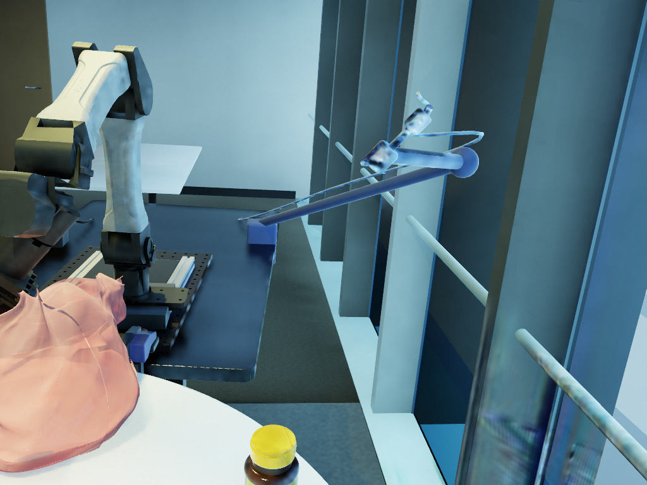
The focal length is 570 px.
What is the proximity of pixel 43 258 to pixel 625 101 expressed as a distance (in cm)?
132.8

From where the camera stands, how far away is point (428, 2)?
201.0cm

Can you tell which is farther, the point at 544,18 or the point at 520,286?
the point at 520,286

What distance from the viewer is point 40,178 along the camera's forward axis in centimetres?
63.2

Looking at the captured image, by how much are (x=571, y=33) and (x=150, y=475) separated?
3.550 ft

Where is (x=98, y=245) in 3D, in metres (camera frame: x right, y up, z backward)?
(-0.566, -0.009, -1.427)

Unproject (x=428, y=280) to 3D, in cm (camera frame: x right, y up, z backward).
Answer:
(43.3, -15.6, -235.2)

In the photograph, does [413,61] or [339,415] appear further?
[339,415]

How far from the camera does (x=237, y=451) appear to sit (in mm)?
639

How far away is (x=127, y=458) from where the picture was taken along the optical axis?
61.3cm

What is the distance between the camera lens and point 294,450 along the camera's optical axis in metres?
0.49

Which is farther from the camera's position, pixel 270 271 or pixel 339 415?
pixel 339 415

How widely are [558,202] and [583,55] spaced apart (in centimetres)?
30.5

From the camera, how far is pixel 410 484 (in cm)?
211.7

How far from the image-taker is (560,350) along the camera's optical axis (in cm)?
136.1

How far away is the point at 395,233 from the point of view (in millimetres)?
2270

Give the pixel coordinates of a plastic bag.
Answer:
[52, 384]

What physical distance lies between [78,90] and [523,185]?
34.97 inches
